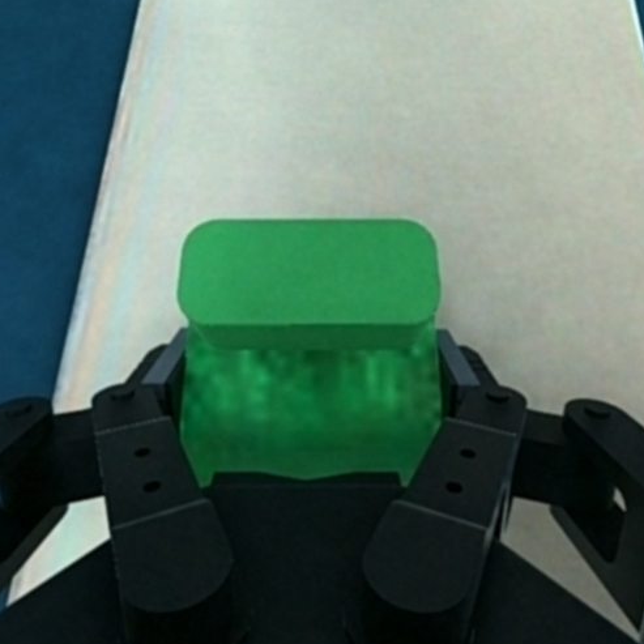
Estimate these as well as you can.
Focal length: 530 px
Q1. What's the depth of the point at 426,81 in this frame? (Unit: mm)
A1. 208 millimetres.

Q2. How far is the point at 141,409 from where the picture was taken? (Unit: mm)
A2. 106 millimetres.

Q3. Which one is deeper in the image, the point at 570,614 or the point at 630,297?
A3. The point at 630,297.

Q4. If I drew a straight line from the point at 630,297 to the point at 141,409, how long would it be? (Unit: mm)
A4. 159 millimetres.

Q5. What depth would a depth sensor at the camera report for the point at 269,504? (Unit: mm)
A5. 82 millimetres.

